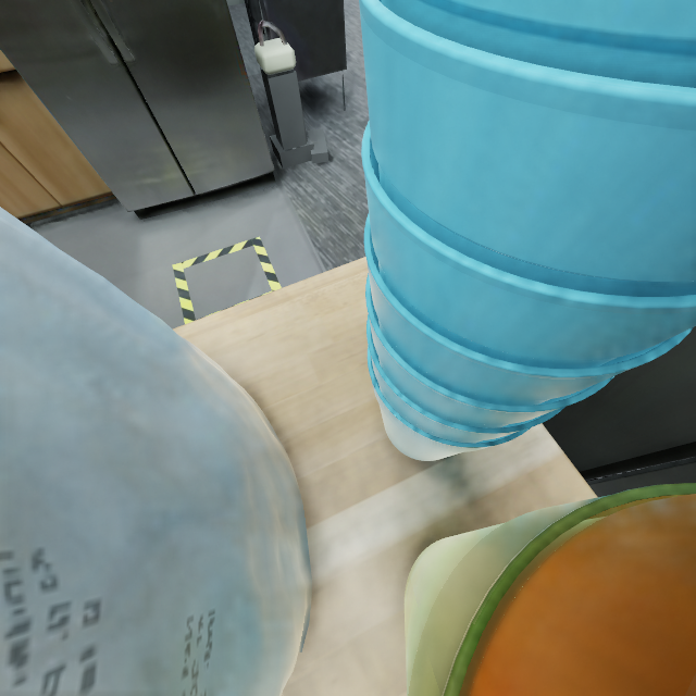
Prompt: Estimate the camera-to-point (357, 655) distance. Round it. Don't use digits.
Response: Fifteen centimetres.

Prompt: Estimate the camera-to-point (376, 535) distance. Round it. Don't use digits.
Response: Seventeen centimetres.

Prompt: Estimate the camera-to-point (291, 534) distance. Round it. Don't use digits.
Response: Fifteen centimetres.

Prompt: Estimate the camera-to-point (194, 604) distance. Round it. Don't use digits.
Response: Seven centimetres.

